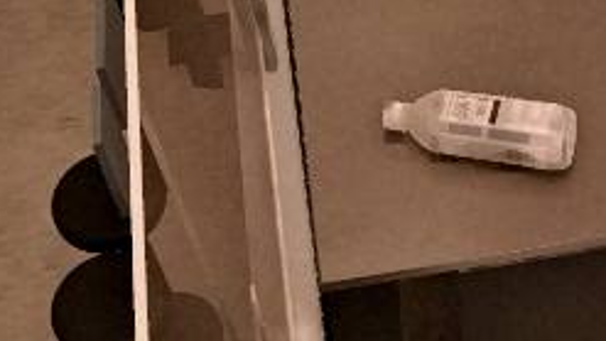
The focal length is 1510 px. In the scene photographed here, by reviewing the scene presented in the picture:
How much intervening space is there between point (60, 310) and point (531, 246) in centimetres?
78.3

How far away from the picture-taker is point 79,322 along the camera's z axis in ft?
6.76

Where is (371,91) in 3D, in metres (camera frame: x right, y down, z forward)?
(0.077, -0.088, 1.697)

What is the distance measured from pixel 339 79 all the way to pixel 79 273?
58.3 cm

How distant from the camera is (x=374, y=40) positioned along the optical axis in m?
1.74

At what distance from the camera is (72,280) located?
2.10m

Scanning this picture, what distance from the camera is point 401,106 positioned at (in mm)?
1622

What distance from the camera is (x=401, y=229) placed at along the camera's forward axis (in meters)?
1.59

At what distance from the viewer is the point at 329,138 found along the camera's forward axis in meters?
1.67

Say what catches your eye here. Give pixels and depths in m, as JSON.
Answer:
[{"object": "plastic bottle", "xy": [528, 138], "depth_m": 1.561}]

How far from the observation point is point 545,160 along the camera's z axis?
61.92 inches

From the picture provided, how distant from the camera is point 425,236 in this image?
5.173 ft

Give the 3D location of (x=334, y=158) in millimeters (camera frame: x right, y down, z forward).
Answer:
(35, -13, 1653)

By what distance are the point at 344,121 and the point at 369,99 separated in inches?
1.56
